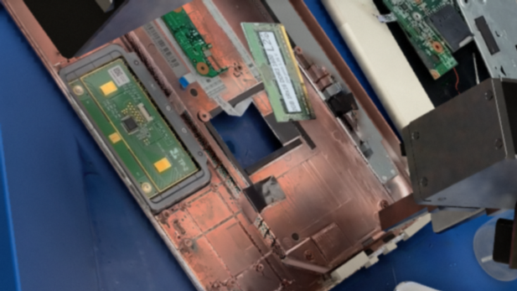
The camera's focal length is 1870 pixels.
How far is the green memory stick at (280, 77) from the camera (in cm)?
120.5
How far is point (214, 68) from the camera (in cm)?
111.2
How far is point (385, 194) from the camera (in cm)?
114.5
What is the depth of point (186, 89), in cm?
109.2
